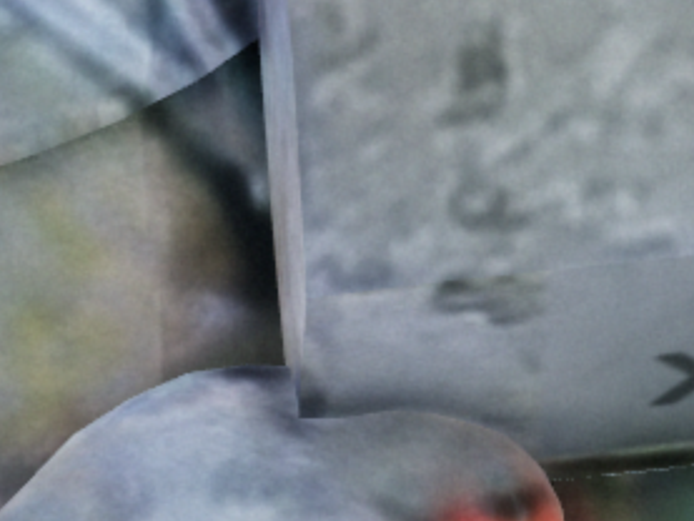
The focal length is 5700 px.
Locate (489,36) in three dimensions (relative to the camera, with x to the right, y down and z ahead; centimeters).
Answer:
(1.8, -2.8, 70.6)

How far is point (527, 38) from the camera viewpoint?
2.317 feet

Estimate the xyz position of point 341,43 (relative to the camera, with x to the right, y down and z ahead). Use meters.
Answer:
(-0.001, -0.027, 0.706)

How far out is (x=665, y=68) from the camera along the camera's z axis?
0.704 m

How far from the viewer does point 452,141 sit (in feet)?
2.296

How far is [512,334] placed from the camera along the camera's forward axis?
27.81 inches

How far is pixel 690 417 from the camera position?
734mm

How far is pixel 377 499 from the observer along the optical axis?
712mm

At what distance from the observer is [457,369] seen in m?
0.713

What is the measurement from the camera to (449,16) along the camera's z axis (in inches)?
27.86

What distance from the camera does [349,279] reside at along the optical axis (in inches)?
27.24

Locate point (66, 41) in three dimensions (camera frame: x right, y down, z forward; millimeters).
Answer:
(-38, -29, 768)
